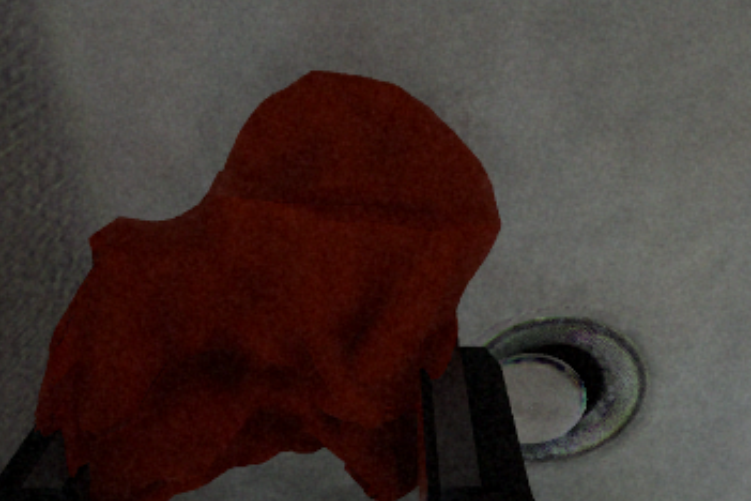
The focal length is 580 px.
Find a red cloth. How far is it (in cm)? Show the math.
Location: (292, 354)
Opposite edges: (213, 479), (343, 73)
Size in the image = √((343 - 213)² + (479 - 73)²) = 426 px
Real size ≈ 6.5 cm
Distance from the camera = focal length · real size / size in the image = 580 · 6.5 / 426 = 8.8 cm
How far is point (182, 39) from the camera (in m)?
0.15
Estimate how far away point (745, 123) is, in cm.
15.5
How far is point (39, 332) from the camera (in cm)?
13.8
